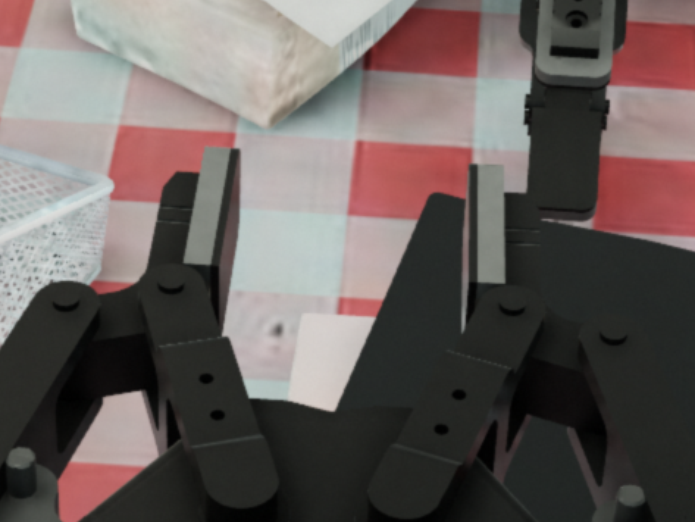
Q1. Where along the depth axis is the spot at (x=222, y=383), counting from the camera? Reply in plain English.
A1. Close to 45.1cm.

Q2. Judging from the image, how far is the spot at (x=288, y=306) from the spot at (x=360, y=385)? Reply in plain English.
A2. Around 11.6cm, point to point.

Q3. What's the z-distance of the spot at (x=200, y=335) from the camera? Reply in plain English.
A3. That's 46.7cm.

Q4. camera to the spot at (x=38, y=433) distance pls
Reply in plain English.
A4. 45.6cm, roughly.

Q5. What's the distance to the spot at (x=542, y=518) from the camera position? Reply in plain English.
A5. Roughly 69.3cm from the viewpoint.

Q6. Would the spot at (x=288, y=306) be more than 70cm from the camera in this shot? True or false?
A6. true

